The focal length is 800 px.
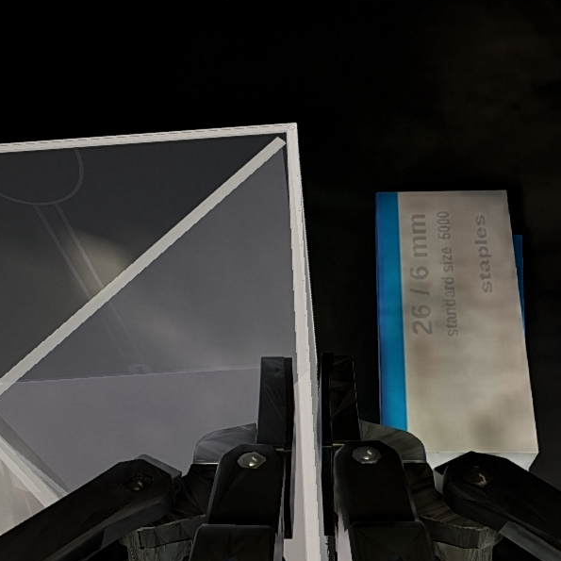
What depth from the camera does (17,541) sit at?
11.9 centimetres

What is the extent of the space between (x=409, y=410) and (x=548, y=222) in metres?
0.135

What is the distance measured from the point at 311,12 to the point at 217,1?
0.056 m

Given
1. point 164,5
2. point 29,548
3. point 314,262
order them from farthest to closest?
point 164,5 → point 314,262 → point 29,548

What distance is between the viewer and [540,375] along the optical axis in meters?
0.328

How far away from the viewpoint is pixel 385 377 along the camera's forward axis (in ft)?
0.946

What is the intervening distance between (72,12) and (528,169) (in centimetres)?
27.3

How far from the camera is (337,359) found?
6.88 inches

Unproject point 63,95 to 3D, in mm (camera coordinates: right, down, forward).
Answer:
(-117, -99, 434)

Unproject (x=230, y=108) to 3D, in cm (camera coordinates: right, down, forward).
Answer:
(-2.6, -8.9, 41.8)

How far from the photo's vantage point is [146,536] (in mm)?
129

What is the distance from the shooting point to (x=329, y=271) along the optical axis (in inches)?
14.29

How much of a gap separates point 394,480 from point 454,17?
36.2 centimetres

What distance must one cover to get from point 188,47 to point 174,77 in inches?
0.89

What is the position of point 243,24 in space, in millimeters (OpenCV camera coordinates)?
(-20, -142, 449)

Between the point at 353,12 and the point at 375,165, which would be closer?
the point at 375,165

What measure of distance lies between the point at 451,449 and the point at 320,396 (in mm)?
124

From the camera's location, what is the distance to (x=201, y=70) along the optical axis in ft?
1.424

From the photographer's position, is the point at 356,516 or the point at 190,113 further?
the point at 190,113

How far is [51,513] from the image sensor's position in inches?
4.92

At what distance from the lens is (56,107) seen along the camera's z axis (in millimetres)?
430

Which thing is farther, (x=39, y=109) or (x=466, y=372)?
(x=39, y=109)

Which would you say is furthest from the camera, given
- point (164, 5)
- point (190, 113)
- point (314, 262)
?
point (164, 5)
